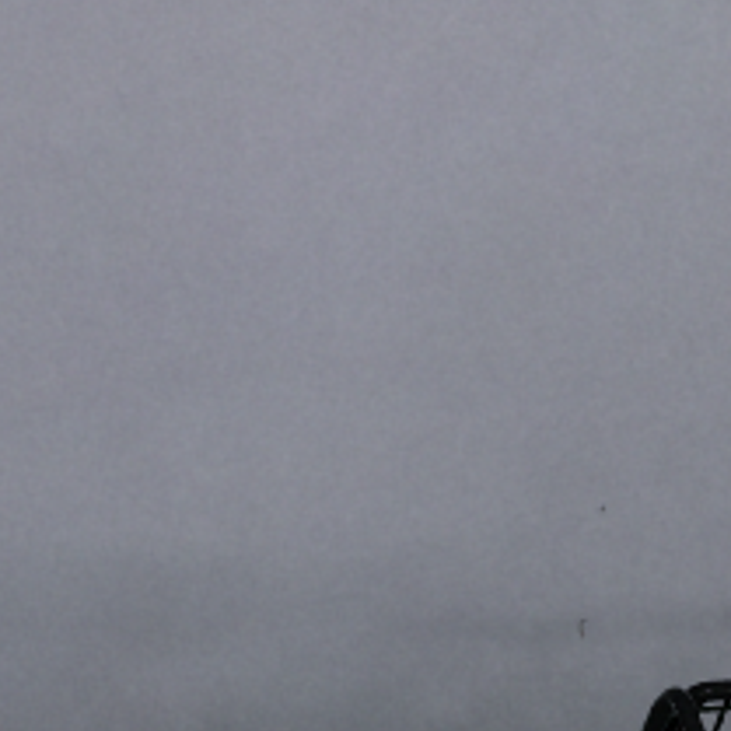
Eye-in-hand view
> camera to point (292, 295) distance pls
Its depth is about 9.5 inches.
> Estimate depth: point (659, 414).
It's about 11.4 inches away.
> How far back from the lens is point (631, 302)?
About 10.5 inches.
